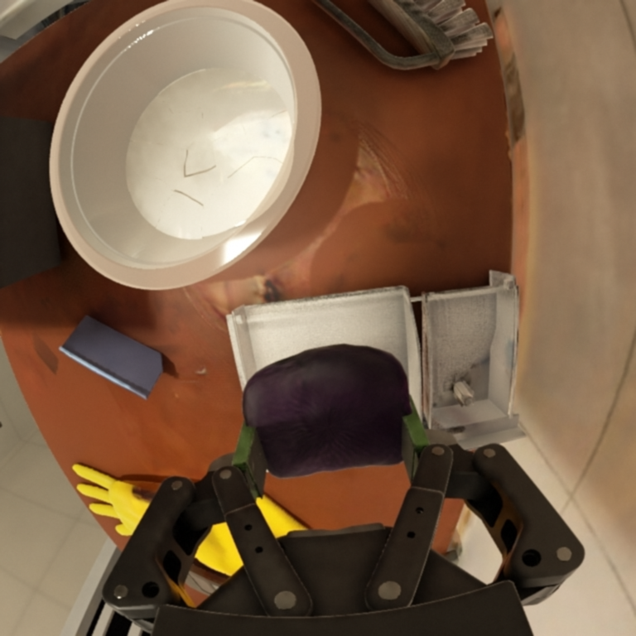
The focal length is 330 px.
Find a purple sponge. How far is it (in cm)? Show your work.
Pixel: (320, 426)
Endpoints: (244, 419), (409, 399)
Span in pixels = √((409 − 244)² + (419 − 399)²) = 166 px
Physical span ≈ 7.2 cm
Distance from the camera = focal length × physical span ÷ span in pixels = 330 × 7.2 ÷ 166 = 14.3 cm
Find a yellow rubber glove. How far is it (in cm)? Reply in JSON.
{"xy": [131, 507], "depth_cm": 26.9}
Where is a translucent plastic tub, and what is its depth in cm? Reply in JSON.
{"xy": [249, 35], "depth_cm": 10.8}
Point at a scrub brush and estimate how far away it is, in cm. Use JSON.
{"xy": [422, 28], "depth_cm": 11.6}
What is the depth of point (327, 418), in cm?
14.1
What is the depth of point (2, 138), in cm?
12.1
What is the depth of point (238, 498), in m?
0.097
